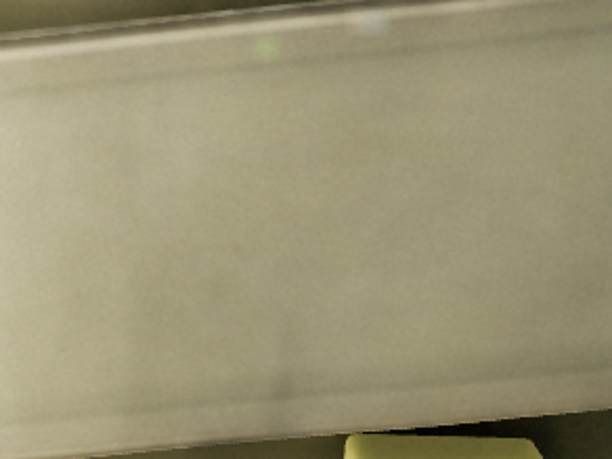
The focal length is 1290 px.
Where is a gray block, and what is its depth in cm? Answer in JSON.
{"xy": [520, 189], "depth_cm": 14.8}
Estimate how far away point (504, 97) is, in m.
0.146
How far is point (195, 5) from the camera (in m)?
0.172
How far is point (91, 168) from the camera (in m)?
0.148
